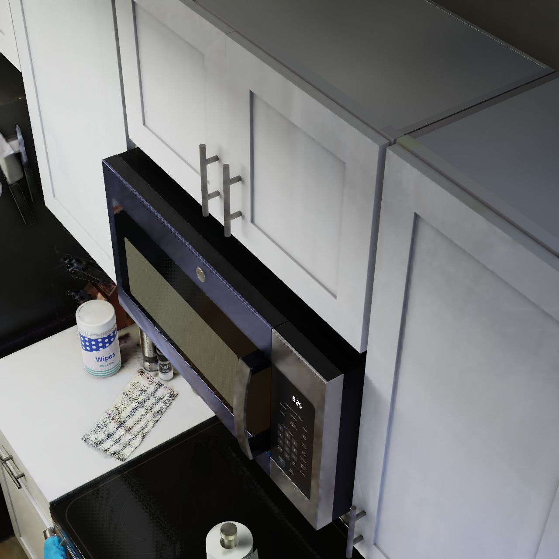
Query: Quick one: depth of the white patterned cloth located at 123,437? Answer in m. Number only.
Result: 2.76
Query: How far would I have to move to get from the white patterned cloth located at 123,437 to the cabinet door located at 162,97 in a straight line? Answer in m. Number only.
Result: 1.17
Query: Is the cabinet door located at 162,97 at less than 4 m from the camera? (yes/no)
Result: Yes.
Query: The point at 320,321 from the kitchen knife located at 7,156, distance? Answer in m. Number only.
Result: 1.27
Query: depth of the point at 74,102
Answer in m. Number only.
Result: 2.28
Query: How far away from the viewer does the kitchen knife located at 7,156 sit? Answer in m. Number only.
Result: 2.66
Query: Find the distance between the point at 375,244 and the point at 556,449. Answer in m. Number only.
Result: 0.39
Query: Of the point at 14,156 and the point at 375,244, which sits deeper in the scene?
Result: point at 14,156
